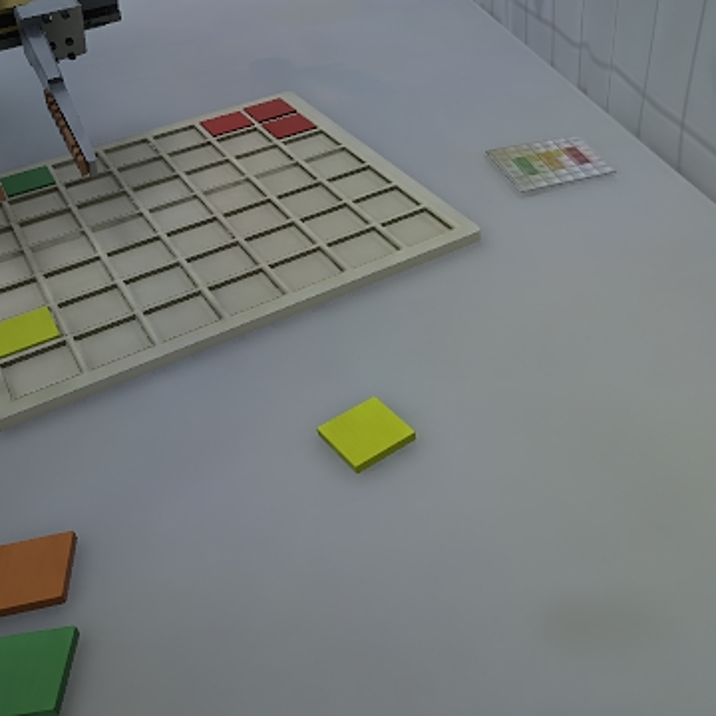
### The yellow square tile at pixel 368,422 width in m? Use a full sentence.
From the image, the width of the yellow square tile at pixel 368,422 is estimated at 0.025 m.

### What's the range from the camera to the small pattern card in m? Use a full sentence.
The camera sees the small pattern card at a depth of 0.446 m.

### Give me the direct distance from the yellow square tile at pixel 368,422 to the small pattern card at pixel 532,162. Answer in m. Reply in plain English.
Straight-line distance, the yellow square tile at pixel 368,422 to the small pattern card at pixel 532,162: 0.208 m.

